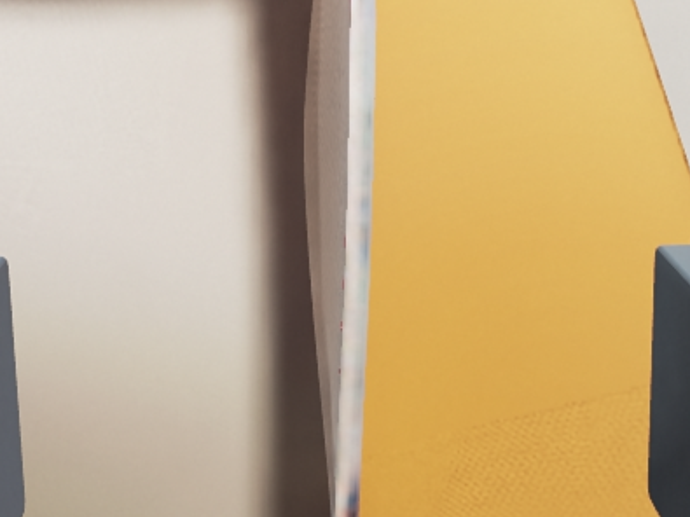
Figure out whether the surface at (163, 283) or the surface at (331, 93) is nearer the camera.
It looks like the surface at (331, 93) is nearer.

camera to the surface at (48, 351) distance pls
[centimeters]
Maybe 31.3 cm.

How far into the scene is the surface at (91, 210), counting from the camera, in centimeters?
The surface at (91, 210) sits about 30.6 cm away.

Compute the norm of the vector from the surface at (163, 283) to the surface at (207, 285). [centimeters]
~0.9 cm

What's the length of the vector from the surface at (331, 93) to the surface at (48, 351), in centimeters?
Somewhere around 13.5 cm.

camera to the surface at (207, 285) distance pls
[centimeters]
I'd estimate 30.0 cm.

